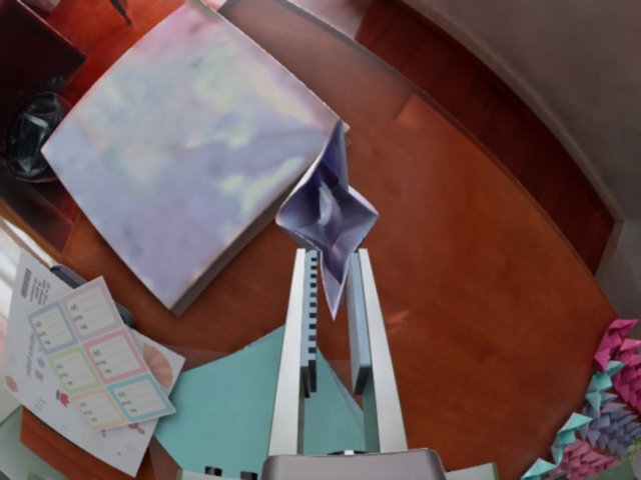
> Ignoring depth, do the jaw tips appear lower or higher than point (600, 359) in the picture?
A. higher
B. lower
A.
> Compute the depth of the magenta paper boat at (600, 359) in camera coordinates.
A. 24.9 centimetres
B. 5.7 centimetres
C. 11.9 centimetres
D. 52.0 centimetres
A.
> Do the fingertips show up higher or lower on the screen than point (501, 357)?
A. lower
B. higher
B.
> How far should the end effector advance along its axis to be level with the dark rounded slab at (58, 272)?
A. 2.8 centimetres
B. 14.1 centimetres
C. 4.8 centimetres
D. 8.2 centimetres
A.
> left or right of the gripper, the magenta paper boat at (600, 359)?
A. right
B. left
A.
